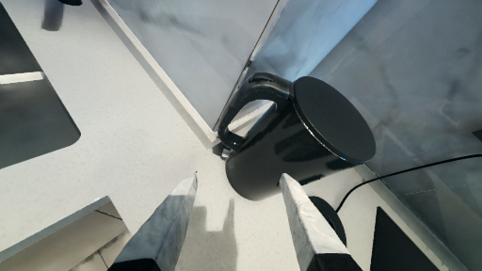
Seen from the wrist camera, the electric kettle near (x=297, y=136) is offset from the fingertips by 2.6in right.
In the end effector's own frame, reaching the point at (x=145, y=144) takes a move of 7.1in left, 2.6in down and 6.5in forward.
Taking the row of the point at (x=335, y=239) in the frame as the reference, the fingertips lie above it.
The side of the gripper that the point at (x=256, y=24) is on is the right.
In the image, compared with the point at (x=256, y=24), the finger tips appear lower.
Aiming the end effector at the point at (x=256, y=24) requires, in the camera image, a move up.
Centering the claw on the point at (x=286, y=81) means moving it 2.2in right and 2.3in up.
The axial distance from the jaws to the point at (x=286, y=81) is 3.7in.
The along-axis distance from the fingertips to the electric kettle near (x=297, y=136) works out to 2.4in.
